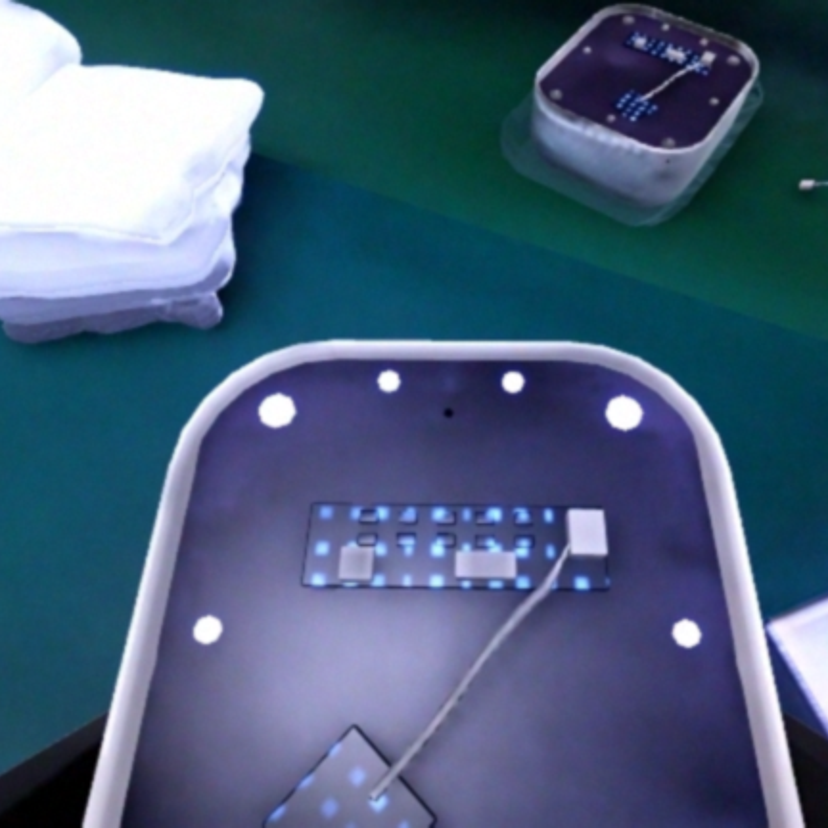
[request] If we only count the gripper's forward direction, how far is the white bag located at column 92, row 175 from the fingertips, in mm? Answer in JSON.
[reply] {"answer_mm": 178}
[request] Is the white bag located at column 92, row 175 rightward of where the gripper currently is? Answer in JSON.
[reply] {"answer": false}
